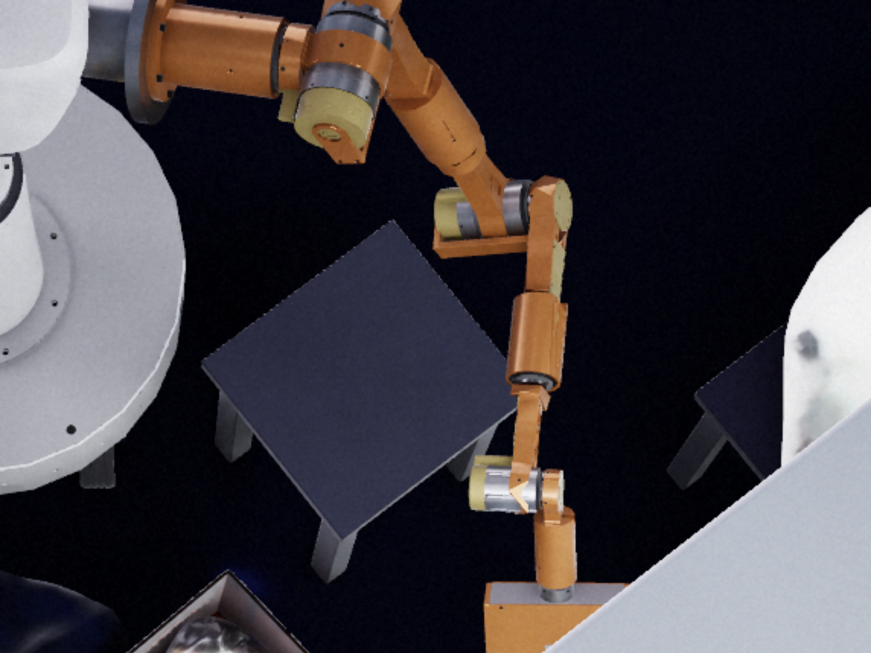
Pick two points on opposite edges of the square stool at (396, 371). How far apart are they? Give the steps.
Actual size: about 30.3 cm
Edge pixels: (277, 463), (470, 315)
Size in pixels = sqrt((470 - 277)^2 + (463 - 315)^2) = 243 px
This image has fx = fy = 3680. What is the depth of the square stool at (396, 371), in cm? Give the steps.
Depth = focal length * actual size / size in pixels = 3680 * 30.3 / 243 = 458.9 cm
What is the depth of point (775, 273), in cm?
502.5
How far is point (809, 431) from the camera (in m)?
4.42
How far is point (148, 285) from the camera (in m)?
4.62
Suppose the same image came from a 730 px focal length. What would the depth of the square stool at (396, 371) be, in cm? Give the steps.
Depth = focal length * actual size / size in pixels = 730 * 30.3 / 243 = 91.0 cm
